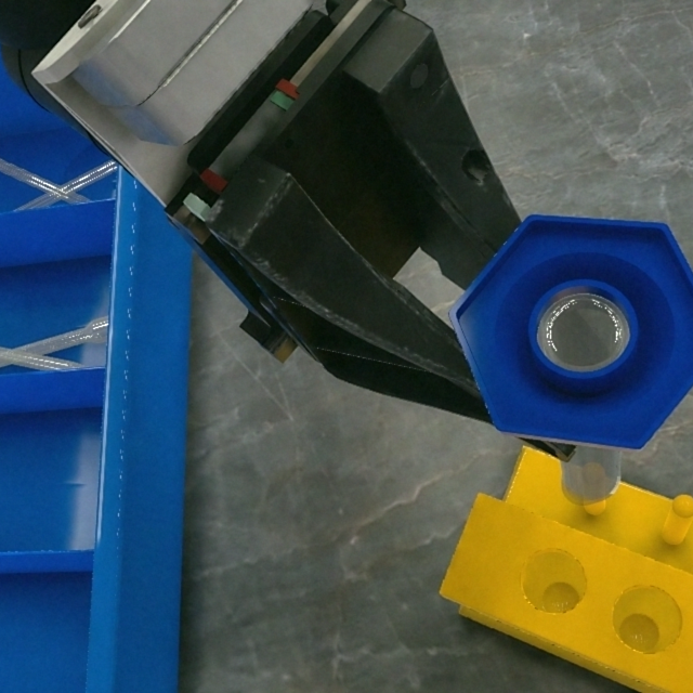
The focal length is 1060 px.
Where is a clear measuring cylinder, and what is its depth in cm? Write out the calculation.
Location: (539, 314)
Endpoints: (504, 435), (672, 231)
Span in the image = sqrt((672 - 504)^2 + (435 - 231)^2) = 264 px
Physical span ≈ 5.8 cm
Distance from the camera = focal length * physical span / span in the image = 1060 * 5.8 / 264 = 23.3 cm
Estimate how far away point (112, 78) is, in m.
0.198
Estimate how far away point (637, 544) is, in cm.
43.3
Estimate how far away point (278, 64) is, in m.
0.255
